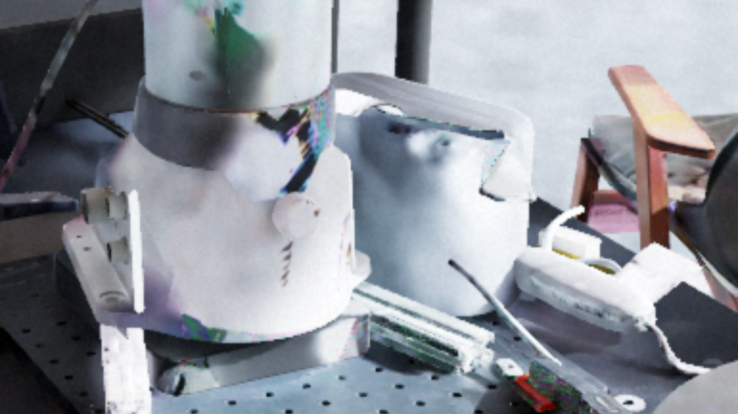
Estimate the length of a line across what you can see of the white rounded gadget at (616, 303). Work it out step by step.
Physical size ≈ 3.2 cm
Endpoints: (605, 327), (627, 283)
Size in the image = sqrt((627 - 605)^2 + (327 - 283)^2) = 49 px
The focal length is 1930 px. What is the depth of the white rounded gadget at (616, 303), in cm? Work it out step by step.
Distance from the camera = focal length * physical size / size in the image = 1930 * 3.2 / 49 = 126.0 cm
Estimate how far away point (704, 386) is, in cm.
63.5
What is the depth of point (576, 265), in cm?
126.0
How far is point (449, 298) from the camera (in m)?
1.261
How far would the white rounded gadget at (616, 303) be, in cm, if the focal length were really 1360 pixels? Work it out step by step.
Distance from the camera = focal length * physical size / size in the image = 1360 * 3.2 / 49 = 88.8 cm
